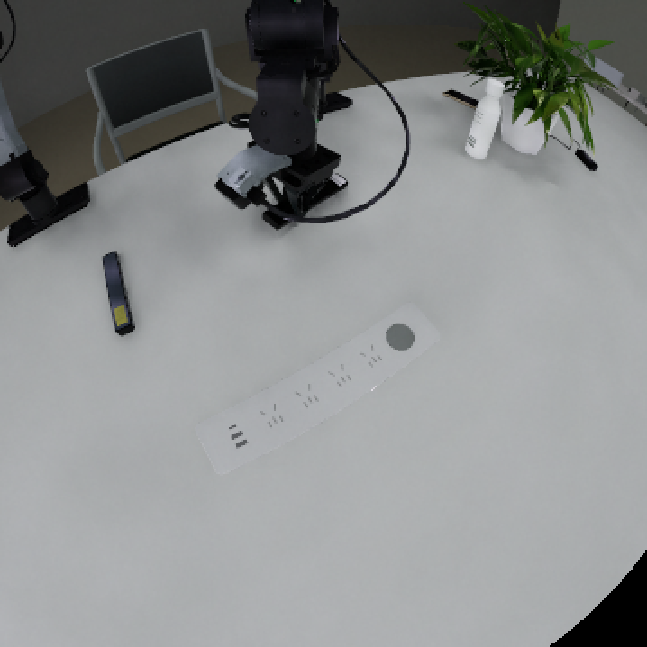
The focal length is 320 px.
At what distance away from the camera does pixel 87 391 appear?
30.8 centimetres

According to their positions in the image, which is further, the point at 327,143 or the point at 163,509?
the point at 327,143

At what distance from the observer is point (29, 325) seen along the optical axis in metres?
0.34

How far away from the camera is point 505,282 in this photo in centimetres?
41.5

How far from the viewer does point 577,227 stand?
1.594 feet

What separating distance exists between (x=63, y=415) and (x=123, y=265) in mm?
229

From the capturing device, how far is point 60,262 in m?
0.39

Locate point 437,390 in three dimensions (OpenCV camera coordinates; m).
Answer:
(0.126, 0.076, 0.342)

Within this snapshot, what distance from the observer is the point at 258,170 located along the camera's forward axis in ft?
1.01

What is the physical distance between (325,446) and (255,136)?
0.29m

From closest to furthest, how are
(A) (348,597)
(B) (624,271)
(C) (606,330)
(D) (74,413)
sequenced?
(A) (348,597) < (D) (74,413) < (C) (606,330) < (B) (624,271)

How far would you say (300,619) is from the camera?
8.80 inches

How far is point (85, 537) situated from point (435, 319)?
47.3 centimetres

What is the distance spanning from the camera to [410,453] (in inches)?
12.19

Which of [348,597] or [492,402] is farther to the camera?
[492,402]

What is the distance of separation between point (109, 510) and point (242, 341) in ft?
0.81

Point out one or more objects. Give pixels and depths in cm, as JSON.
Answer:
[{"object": "white socket strip", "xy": [334, 370], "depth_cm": 34.5}, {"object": "white bottle", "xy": [487, 116], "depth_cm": 47.1}, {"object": "long dark box", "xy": [119, 300], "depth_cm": 35.6}, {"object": "green plant", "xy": [527, 130], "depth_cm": 54.0}]

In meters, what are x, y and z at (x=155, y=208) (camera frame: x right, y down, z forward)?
(-0.273, -0.184, 0.453)
